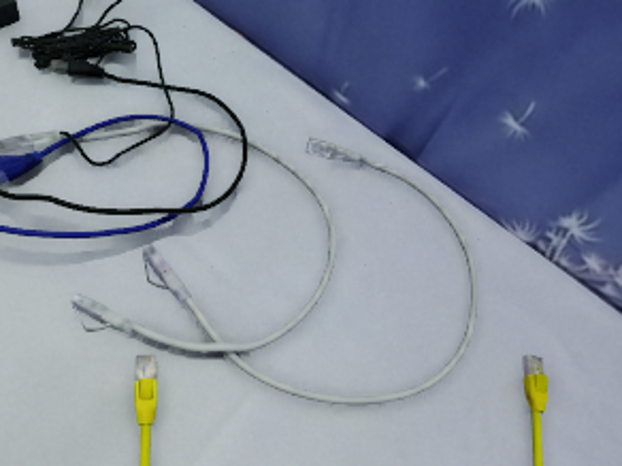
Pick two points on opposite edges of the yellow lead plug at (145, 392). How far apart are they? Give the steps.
True size: about 3.9 cm
Opposite edges: (145, 355), (145, 425)
Size in pixels = 425 - 355 = 70 px
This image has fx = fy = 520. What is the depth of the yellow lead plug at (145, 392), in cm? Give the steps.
Depth = focal length * true size / size in pixels = 520 * 3.9 / 70 = 29.0 cm
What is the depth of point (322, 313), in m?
0.357
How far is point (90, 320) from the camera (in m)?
0.318
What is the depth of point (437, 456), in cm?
32.5
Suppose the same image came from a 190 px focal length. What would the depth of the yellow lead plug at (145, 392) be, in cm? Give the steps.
Depth = focal length * true size / size in pixels = 190 * 3.9 / 70 = 10.6 cm
